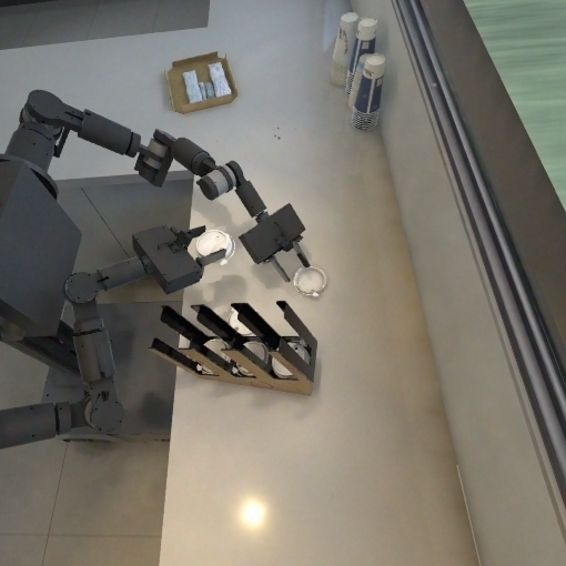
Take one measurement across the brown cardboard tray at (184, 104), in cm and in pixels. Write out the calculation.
Real size ≈ 26.6 cm
Edge pixels: (168, 90), (231, 75)
Apparent size = √((231 - 168)² + (90 - 75)²) = 65 px
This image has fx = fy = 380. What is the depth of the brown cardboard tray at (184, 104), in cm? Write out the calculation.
Depth = focal length · real size / apparent size = 380 · 26.6 / 65 = 155.5 cm
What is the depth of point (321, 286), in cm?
106.6
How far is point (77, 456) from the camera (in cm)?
168.6
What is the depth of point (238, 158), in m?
1.33
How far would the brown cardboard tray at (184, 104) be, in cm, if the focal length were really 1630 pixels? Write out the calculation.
Depth = focal length · real size / apparent size = 1630 · 26.6 / 65 = 667.0 cm
